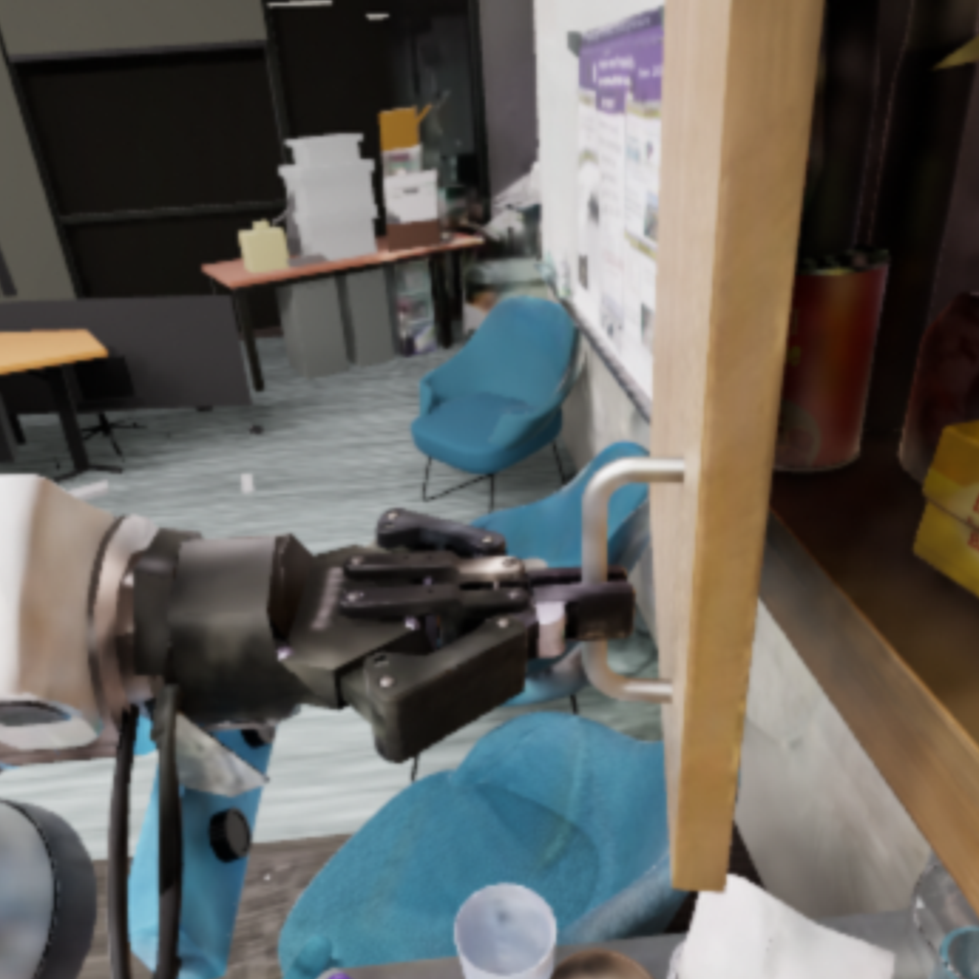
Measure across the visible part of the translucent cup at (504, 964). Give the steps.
True span ~ 7.7 cm
Endpoints: (462, 964), (552, 964)
Apparent span = 552 - 462 = 90 px
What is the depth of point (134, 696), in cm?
27.8
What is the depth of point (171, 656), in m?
0.274
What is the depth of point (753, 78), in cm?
17.8
